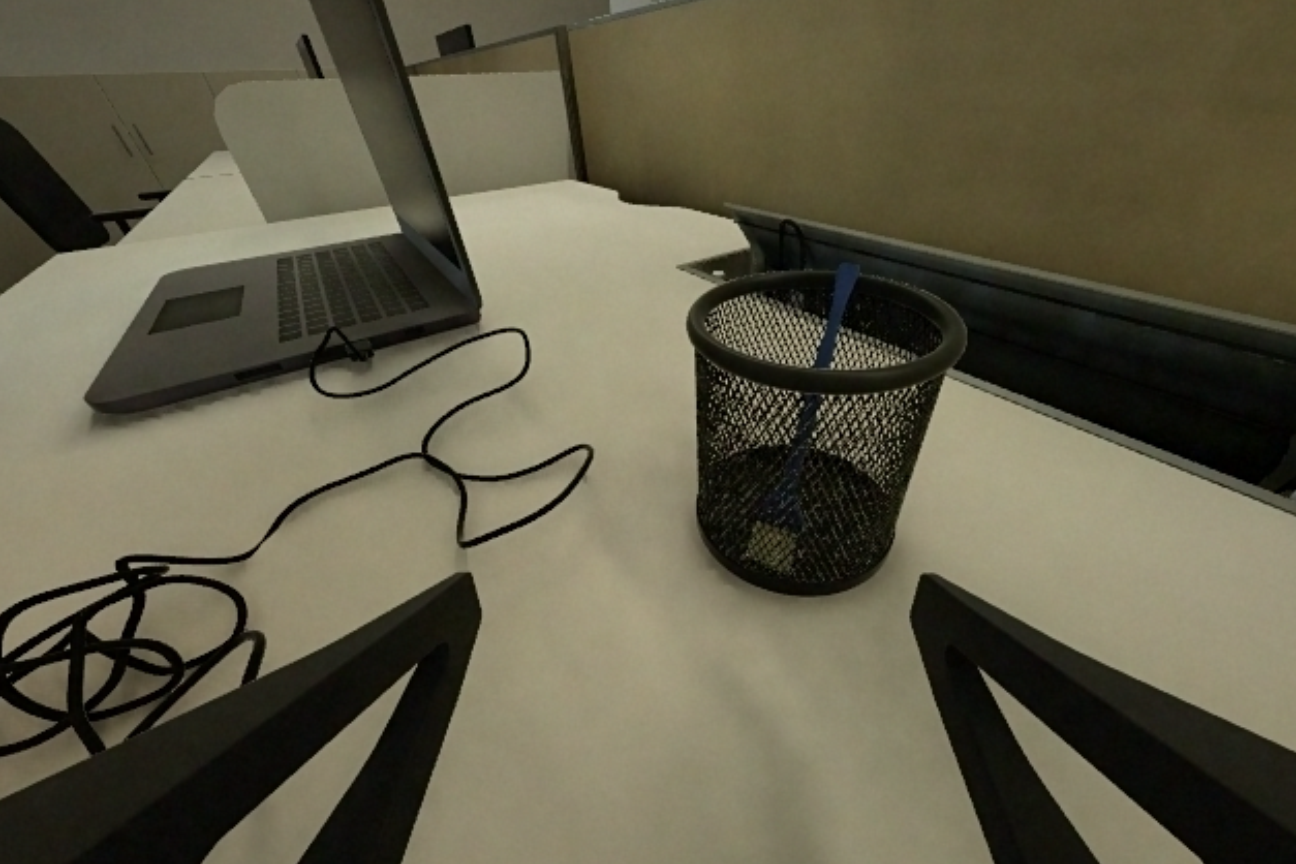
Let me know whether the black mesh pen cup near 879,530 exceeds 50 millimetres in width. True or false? true
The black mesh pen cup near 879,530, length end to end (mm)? 125 millimetres
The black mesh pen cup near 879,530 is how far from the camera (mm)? 169 millimetres
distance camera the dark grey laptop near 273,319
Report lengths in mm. 393 millimetres
